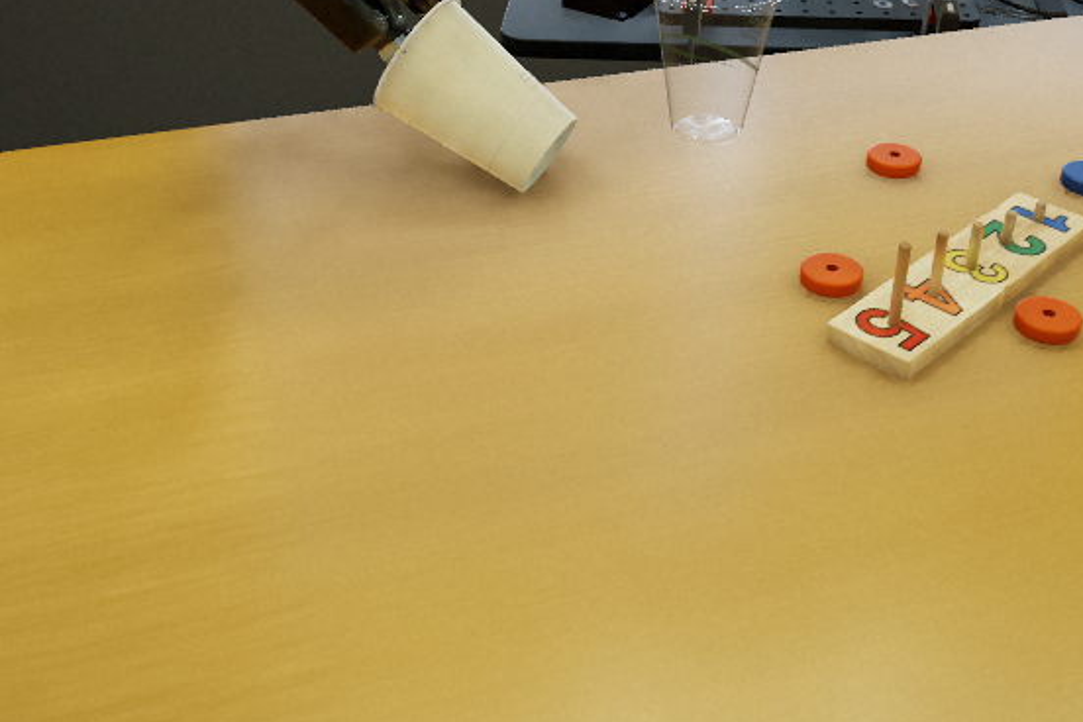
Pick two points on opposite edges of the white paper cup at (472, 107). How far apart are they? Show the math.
Actual size ~ 7.2 cm
Edge pixels: (445, 146), (510, 55)
Size in the image = sqrt((510 - 445)**2 + (146 - 55)**2) = 112 px
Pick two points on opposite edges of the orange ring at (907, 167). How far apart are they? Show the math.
Actual size ~ 3.8 cm
Edge pixels: (865, 160), (921, 160)
Size in the image = 921 - 865 = 56 px
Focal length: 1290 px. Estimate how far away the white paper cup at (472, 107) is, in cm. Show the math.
Distance = focal length * actual size / size in the image = 1290 * 7.2 / 112 = 82.9 cm
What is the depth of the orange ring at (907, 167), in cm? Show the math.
Distance = focal length * actual size / size in the image = 1290 * 3.8 / 56 = 87.5 cm
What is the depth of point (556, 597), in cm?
55.5
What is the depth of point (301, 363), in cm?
68.7
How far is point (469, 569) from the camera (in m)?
0.567
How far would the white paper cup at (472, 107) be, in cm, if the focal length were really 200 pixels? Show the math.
Distance = focal length * actual size / size in the image = 200 * 7.2 / 112 = 12.9 cm
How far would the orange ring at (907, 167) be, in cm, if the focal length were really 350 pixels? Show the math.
Distance = focal length * actual size / size in the image = 350 * 3.8 / 56 = 23.8 cm
